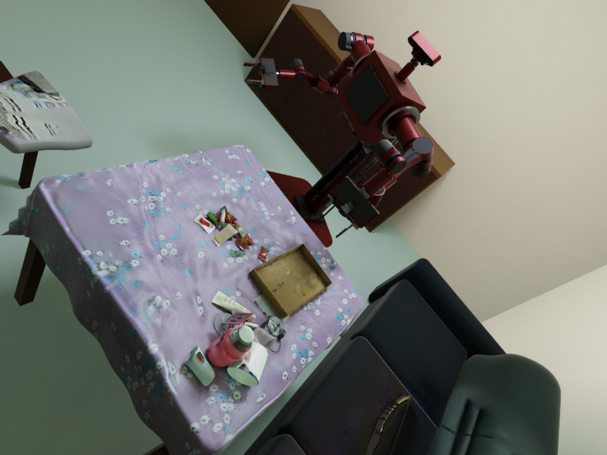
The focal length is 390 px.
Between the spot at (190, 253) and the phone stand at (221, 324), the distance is 0.26 metres.
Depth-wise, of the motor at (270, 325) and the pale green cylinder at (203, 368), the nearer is the pale green cylinder.
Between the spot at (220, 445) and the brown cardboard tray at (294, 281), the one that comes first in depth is the spot at (220, 445).
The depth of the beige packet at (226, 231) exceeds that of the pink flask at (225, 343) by 0.34 metres.
